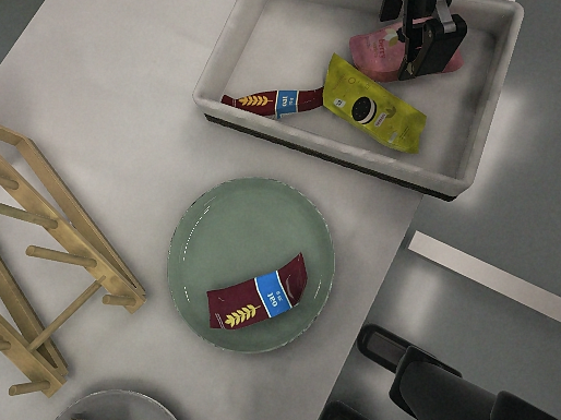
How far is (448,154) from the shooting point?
361 millimetres

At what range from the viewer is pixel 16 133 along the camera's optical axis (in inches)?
17.64

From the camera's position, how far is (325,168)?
1.280 feet

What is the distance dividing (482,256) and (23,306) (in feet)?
3.485

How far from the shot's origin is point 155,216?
1.371 feet

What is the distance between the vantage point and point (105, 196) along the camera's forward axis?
43.6 cm

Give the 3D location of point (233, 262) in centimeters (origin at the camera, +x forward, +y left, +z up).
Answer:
(38.4, 5.2, -5.7)

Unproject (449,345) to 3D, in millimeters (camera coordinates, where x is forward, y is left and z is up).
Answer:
(973, -471, -376)

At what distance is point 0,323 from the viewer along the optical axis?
366 mm

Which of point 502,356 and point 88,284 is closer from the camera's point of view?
point 88,284

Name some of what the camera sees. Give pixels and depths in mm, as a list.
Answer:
- wooden plate rack (109,266): 370 mm
- yellow snack bag (371,103): 363 mm

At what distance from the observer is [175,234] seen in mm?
387

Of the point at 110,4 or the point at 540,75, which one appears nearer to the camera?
the point at 110,4

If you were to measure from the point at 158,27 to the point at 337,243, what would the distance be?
0.385 metres

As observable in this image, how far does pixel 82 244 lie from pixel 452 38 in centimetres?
39.7

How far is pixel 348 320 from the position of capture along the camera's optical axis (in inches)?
13.99

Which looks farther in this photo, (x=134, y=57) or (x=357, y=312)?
(x=134, y=57)

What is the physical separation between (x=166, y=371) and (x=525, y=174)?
1104 mm
